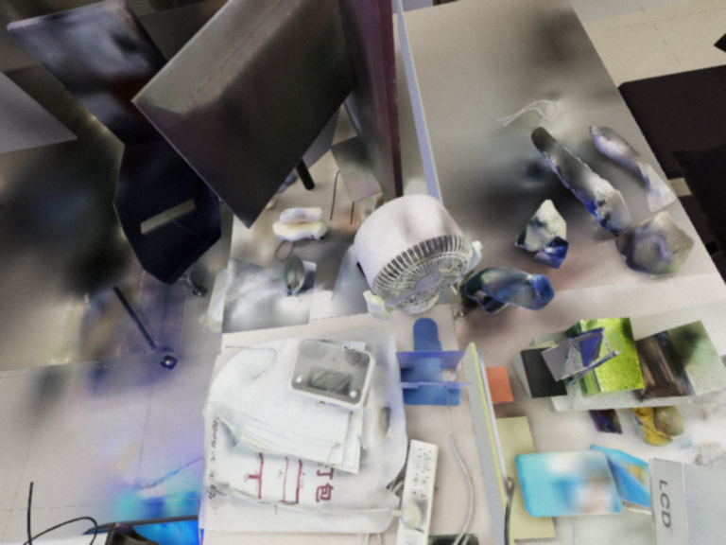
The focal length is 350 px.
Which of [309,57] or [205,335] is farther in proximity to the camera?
[205,335]

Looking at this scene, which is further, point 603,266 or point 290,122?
point 603,266

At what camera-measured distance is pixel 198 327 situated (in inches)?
69.28

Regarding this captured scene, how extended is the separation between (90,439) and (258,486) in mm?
1412

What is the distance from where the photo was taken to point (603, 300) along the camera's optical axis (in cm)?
80.5

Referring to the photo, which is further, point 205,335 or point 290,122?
point 205,335

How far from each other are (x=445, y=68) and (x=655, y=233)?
2.721ft

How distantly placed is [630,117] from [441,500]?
3.718ft

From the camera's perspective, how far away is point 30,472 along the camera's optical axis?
5.216 feet

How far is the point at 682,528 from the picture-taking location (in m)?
0.471

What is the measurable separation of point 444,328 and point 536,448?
303mm

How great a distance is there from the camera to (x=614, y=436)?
2.283ft

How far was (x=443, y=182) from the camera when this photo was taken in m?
1.003

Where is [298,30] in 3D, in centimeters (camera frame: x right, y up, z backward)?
(-11.2, 41.9, -59.8)

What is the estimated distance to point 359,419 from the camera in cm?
72.9

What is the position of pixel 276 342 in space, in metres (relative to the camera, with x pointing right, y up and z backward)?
(-0.206, -0.168, -0.822)

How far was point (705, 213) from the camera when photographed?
3.071ft

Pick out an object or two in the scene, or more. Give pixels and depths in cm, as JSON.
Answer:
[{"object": "desk fan", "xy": [422, 245], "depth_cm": 66.6}]
